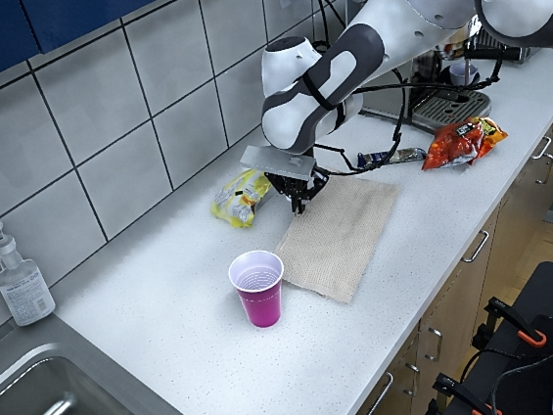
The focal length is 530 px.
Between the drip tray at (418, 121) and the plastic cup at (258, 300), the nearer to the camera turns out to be the plastic cup.
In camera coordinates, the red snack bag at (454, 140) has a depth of 116 cm.
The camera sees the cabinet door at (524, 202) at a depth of 162 cm.
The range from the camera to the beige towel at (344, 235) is 106 cm.
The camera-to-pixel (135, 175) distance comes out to 114 cm.
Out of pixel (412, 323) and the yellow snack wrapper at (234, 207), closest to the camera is pixel (412, 323).
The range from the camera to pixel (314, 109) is 74 cm.
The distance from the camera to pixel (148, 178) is 117 cm.
